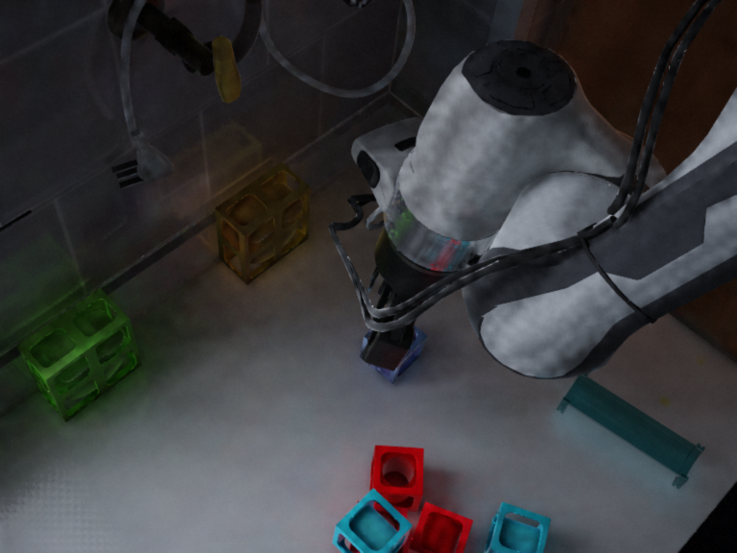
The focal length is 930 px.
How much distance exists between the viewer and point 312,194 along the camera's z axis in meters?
1.048

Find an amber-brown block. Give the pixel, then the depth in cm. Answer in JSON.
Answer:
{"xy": [256, 213], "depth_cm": 92.4}

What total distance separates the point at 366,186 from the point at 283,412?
296mm

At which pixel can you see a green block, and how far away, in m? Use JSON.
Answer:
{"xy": [68, 346], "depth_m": 0.826}

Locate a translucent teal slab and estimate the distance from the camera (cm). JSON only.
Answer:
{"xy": [637, 431], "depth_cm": 91.2}

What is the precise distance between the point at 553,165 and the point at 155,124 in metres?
0.362

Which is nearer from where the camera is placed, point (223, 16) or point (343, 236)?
point (223, 16)

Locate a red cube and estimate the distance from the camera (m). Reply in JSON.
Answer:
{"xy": [389, 460], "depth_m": 0.842}

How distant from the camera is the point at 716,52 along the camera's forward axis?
2.635 feet

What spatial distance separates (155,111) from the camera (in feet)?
2.558

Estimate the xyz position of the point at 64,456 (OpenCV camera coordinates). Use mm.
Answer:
(-282, 167, 859)

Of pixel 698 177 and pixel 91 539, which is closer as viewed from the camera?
pixel 698 177

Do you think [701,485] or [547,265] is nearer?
[547,265]

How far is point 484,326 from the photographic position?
572 mm

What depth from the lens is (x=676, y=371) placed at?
0.960m

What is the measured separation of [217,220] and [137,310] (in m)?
0.124

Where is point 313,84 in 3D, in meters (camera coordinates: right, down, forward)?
(-0.050, -0.172, 0.833)

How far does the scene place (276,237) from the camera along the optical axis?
955mm

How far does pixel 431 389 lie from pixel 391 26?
379 millimetres

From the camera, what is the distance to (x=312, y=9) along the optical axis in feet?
2.780

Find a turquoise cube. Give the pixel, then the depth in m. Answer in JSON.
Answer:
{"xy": [364, 522], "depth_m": 0.761}

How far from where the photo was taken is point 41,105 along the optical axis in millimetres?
679
